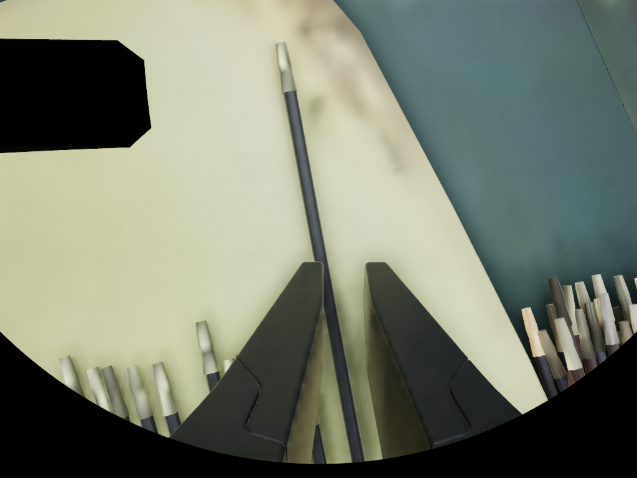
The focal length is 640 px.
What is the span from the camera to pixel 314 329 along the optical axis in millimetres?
102

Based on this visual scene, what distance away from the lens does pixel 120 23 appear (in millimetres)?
131

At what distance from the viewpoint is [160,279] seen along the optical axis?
0.13 metres

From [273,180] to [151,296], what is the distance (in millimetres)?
34

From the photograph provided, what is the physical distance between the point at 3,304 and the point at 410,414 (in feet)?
0.28

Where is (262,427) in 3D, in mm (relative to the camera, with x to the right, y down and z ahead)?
(-7, 24, 81)

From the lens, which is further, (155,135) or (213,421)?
(155,135)

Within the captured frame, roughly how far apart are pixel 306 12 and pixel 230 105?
0.03 metres

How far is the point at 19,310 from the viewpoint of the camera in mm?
128

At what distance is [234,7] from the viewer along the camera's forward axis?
0.13 m

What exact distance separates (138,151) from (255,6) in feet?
0.13

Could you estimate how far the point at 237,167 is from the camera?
0.13 meters

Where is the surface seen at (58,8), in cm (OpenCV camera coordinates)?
(-5.3, -4.7, 13.1)

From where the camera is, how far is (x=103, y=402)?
12.6 centimetres

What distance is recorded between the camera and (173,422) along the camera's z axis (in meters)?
0.13

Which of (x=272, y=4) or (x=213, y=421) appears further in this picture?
(x=272, y=4)
